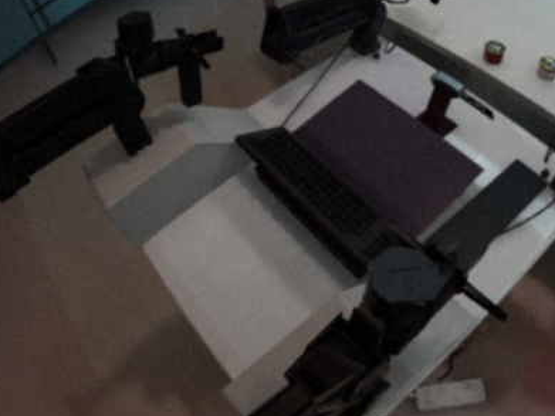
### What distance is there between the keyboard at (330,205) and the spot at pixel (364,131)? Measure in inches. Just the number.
9.0

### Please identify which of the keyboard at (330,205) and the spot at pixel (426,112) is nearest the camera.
keyboard at (330,205)

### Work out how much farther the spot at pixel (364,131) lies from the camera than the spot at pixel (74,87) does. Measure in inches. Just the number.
8.3

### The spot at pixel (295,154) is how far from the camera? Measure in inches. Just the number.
33.2

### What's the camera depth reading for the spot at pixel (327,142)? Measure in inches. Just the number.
35.7

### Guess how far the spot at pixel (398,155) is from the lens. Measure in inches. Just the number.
33.1

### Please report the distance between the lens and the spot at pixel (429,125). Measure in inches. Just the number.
35.3

